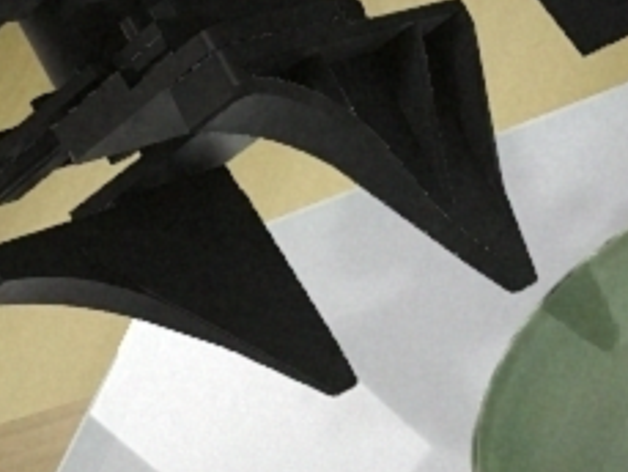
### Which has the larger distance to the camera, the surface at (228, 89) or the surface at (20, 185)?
the surface at (20, 185)

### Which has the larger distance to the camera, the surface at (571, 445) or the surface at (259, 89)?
the surface at (571, 445)

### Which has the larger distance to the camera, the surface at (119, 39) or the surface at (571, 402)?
the surface at (571, 402)

